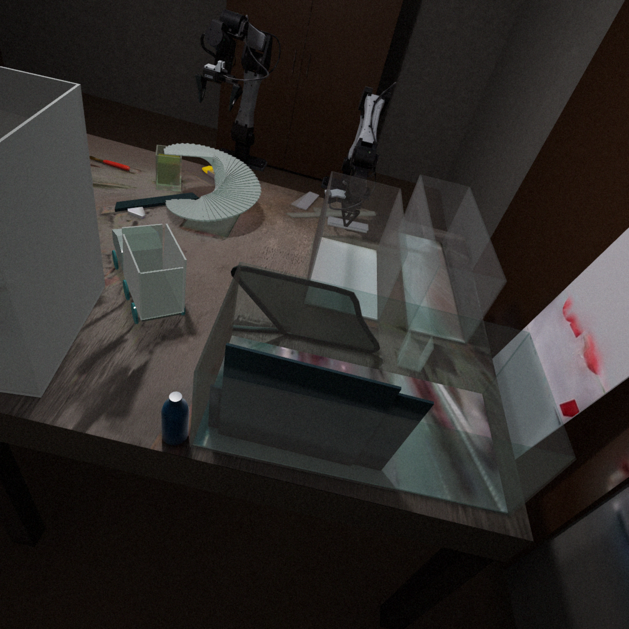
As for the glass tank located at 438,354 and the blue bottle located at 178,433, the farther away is the glass tank.
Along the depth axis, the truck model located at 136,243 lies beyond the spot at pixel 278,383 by 14.6 inches.
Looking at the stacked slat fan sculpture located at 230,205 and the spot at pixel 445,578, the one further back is the stacked slat fan sculpture located at 230,205.
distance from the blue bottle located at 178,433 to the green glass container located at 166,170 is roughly 39.9 inches
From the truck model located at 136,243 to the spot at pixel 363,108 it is 37.5 inches.
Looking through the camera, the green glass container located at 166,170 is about 60.4 inches away.
